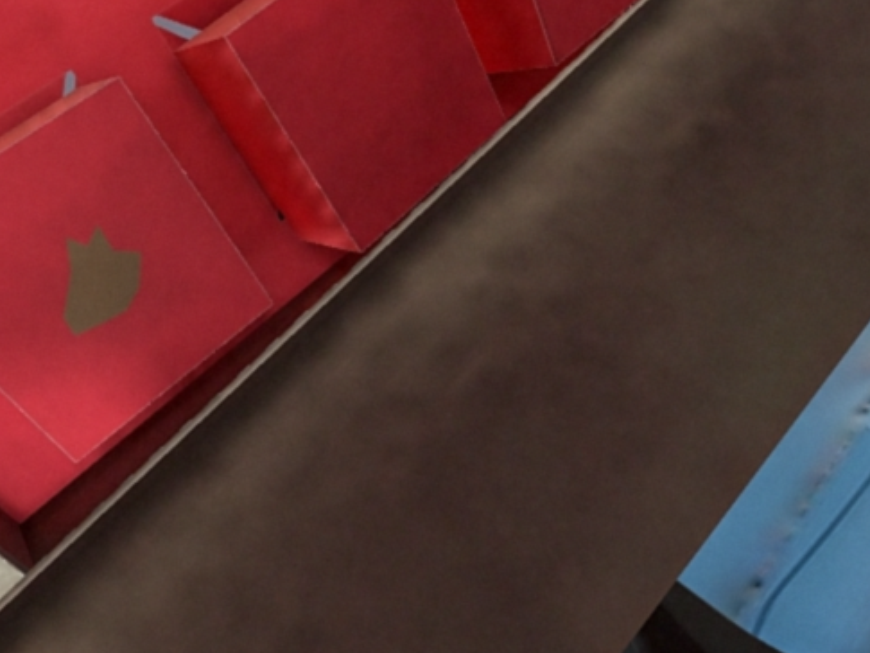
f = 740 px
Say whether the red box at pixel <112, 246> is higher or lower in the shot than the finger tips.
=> higher
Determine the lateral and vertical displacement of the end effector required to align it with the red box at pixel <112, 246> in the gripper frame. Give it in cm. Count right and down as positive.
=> (-9.0, -1.5)
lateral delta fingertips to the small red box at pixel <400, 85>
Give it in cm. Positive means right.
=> -0.7
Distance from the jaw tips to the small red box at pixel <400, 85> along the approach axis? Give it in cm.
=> 18.5
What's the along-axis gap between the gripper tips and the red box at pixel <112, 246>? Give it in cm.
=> 12.0
